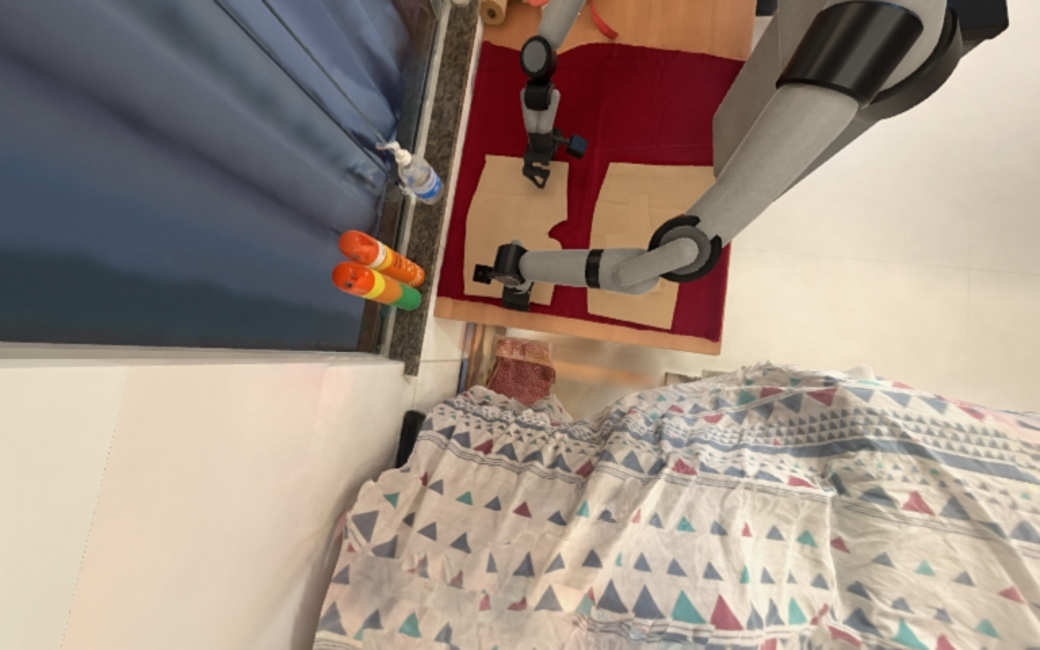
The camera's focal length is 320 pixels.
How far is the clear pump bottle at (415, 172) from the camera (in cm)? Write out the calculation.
Real size: about 17.5 cm
Edge pixels: (390, 140), (438, 201)
Size in pixels = sqrt((438 - 390)^2 + (201 - 140)^2) = 78 px
Depth = focal length * real size / size in pixels = 320 * 17.5 / 78 = 71.8 cm
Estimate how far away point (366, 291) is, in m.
0.591
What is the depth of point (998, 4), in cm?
41.2
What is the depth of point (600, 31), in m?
0.901
